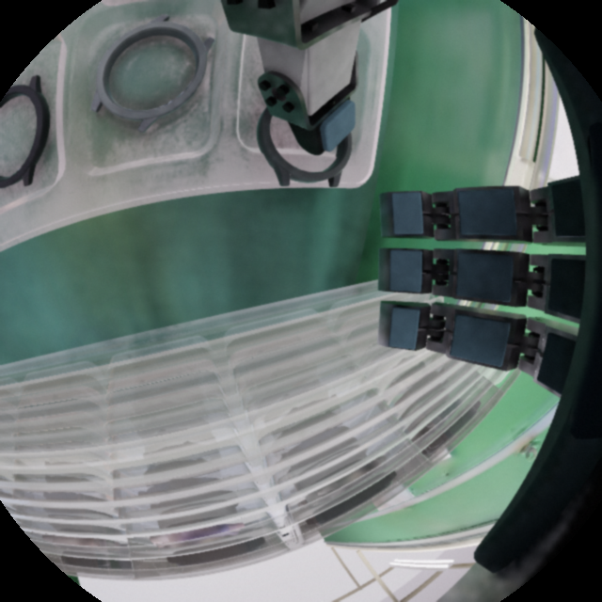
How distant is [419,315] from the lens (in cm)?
12.2

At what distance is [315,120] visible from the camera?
7.6cm

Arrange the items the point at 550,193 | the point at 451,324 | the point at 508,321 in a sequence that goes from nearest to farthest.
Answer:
the point at 550,193, the point at 508,321, the point at 451,324

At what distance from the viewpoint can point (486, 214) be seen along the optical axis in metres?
0.089

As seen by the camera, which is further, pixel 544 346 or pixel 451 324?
pixel 451 324

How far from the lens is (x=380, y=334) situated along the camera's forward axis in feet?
0.443

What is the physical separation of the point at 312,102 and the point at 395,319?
0.355ft

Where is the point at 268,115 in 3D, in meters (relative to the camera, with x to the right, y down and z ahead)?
(-0.015, -0.084, 0.090)

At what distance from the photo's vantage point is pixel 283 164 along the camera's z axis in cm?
10.0

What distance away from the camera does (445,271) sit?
12.4 centimetres

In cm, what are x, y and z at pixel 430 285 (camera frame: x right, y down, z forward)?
(7.3, -0.9, 12.7)

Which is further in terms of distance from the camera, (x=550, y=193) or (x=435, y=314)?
(x=435, y=314)

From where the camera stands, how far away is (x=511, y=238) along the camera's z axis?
84 millimetres

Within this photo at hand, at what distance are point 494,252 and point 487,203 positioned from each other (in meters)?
0.024

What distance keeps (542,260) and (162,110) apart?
7.18 inches

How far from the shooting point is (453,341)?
110 mm

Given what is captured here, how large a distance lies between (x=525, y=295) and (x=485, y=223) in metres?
0.042
